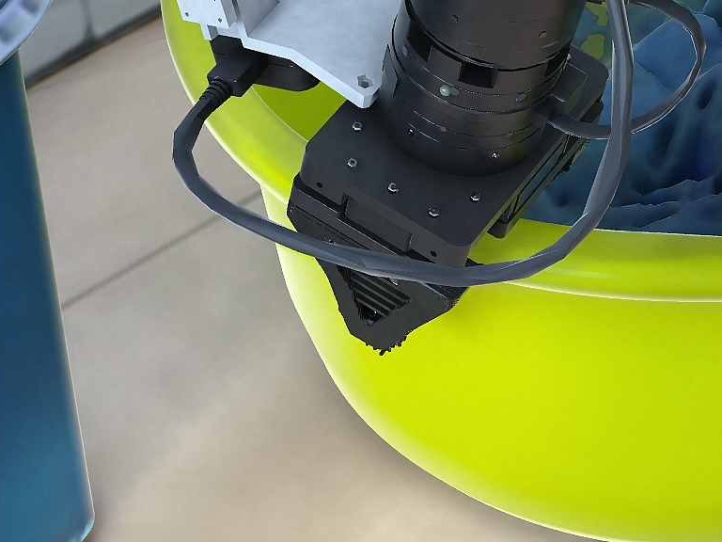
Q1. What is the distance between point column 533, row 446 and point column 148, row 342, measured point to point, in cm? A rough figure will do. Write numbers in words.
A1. Twenty-three centimetres.

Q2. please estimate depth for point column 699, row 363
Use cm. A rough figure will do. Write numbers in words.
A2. One hundred sixteen centimetres.

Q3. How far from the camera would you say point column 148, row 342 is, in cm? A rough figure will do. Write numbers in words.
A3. One hundred thirty-nine centimetres.

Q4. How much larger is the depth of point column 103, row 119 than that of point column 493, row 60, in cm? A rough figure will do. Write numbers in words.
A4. Forty-seven centimetres.

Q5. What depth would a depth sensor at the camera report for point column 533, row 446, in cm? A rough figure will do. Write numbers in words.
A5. One hundred twenty-two centimetres.

